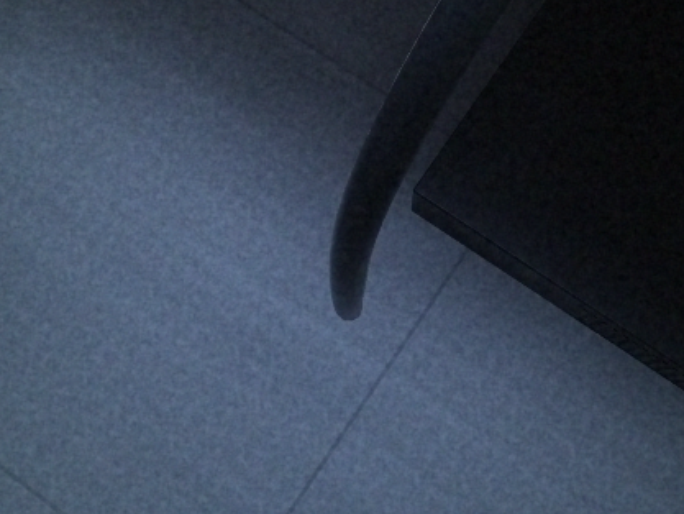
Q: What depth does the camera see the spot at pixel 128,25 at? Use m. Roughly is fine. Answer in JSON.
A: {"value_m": 1.04}
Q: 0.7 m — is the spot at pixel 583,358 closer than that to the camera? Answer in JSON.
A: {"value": false}
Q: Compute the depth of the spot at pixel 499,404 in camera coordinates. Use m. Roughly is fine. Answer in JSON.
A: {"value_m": 0.93}
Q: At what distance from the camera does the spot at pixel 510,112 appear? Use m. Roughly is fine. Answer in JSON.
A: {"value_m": 0.89}
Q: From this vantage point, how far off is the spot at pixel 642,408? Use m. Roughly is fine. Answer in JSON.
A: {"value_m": 0.92}
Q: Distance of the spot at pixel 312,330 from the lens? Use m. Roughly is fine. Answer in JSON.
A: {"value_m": 0.95}
